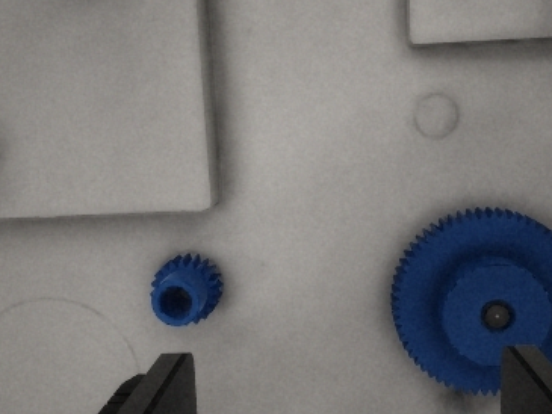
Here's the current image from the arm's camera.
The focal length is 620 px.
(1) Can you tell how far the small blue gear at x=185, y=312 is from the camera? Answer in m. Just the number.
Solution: 0.201
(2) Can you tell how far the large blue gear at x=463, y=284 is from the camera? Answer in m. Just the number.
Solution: 0.190
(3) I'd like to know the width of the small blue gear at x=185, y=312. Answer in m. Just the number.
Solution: 0.021
